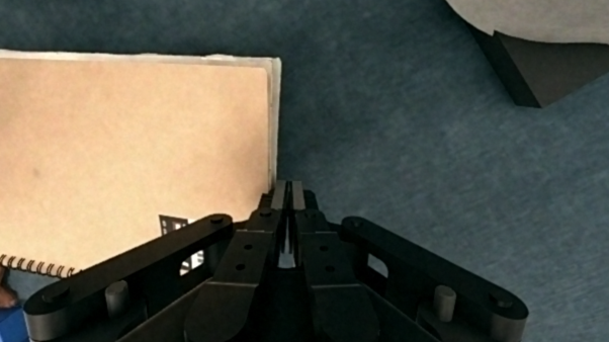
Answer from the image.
Input: How far would the fingers have to move in a straight line to touch the surface at [520, 233]? A rough figure will do. Reply in plain English.
Output: Distance from the claw tips to the surface at [520, 233] is estimated at 17 cm.
Input: Relative to where the hand is now, is the surface at [383, 175] left or right? Reply in plain English.
Output: To line up with the surface at [383, 175], the gripper must shift right.
Input: How far away along the pointing direction is the surface at [383, 175] from the gripper fingertips? A rough figure will do. Reply in plain English.
Output: The surface at [383, 175] lies ahead of the gripper tips, along the gripper axis, by 5 cm.
